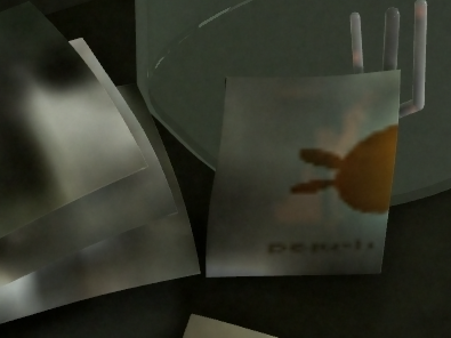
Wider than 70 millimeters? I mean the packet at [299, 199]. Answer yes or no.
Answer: no
